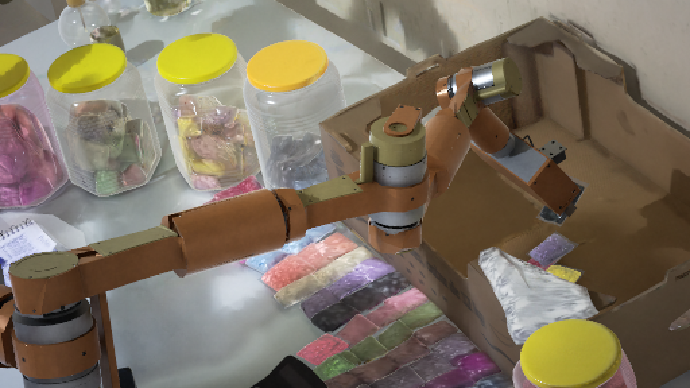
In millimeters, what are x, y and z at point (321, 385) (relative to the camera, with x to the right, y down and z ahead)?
(-30, 245, 2736)

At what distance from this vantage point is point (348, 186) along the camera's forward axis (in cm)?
227.0

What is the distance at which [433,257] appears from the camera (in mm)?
2793

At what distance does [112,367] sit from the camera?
218.3 cm

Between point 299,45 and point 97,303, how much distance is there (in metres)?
0.962

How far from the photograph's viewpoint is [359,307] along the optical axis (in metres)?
2.881

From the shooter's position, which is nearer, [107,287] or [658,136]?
[107,287]

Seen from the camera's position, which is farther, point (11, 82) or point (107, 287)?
point (11, 82)

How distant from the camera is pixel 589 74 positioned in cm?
303.6

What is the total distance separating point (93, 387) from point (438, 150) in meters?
0.512

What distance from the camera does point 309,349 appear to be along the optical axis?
2.836 meters

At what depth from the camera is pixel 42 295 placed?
6.909 ft

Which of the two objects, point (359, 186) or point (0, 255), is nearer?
point (359, 186)

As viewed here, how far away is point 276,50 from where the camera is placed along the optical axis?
3049mm

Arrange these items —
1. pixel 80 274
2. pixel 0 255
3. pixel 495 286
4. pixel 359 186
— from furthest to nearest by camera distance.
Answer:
pixel 0 255
pixel 495 286
pixel 359 186
pixel 80 274

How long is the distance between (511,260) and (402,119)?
0.412 m

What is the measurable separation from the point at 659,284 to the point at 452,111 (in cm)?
33.8

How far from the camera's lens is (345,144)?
2.897 m

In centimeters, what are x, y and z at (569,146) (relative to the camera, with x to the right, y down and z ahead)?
(32.5, -6.9, 310.6)

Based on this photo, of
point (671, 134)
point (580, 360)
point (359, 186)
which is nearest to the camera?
point (359, 186)

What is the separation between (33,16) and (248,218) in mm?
2131

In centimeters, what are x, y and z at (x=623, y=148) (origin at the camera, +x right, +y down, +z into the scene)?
(39.5, -6.4, 304.3)

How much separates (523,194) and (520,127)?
0.162 metres
